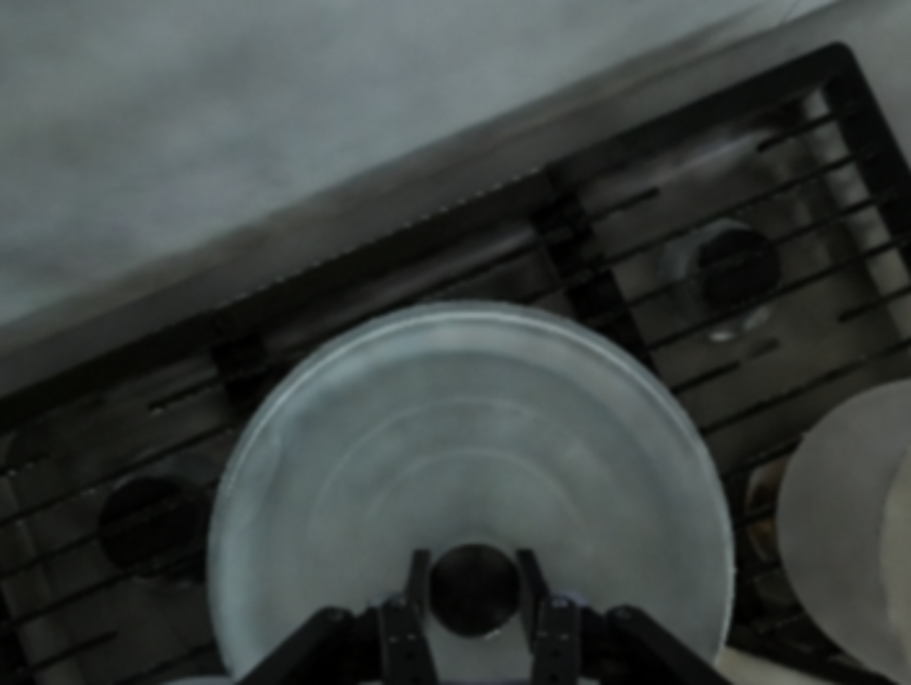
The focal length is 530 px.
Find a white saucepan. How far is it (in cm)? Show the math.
Position in the image: (844, 543)
Endpoints: (853, 655), (901, 380)
Span in the image = √((901 - 853)² + (655 - 380)²) = 279 px
Physical span ≈ 16.6 cm
Distance from the camera = focal length × physical span / span in the image = 530 × 16.6 / 279 = 31.5 cm
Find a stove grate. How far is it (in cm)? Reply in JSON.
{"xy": [402, 251], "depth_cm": 38.9}
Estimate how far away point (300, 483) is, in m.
0.234
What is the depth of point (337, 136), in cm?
34.2
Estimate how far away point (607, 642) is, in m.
0.157
